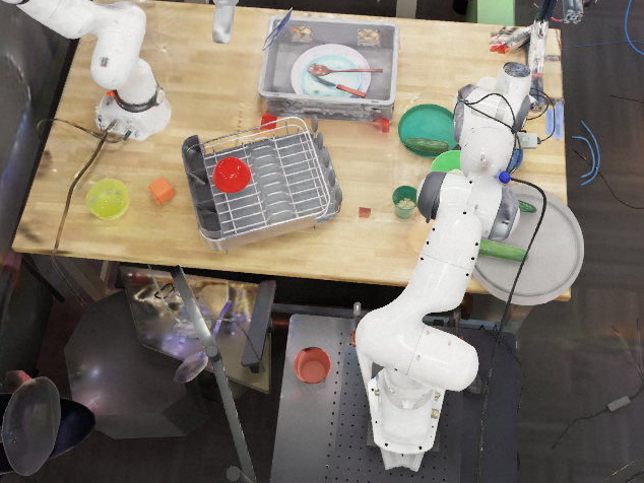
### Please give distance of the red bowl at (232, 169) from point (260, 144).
Around 0.16 metres.

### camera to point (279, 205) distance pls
Around 2.15 metres.

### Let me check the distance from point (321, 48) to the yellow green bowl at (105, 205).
Around 0.81 metres.

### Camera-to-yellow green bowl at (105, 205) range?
Around 2.19 metres.

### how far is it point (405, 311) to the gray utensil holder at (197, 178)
Around 0.82 metres.

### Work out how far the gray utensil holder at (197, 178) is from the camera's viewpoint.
Around 2.09 metres.

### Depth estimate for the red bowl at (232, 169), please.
Around 2.11 metres.

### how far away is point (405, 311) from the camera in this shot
Around 1.53 metres.

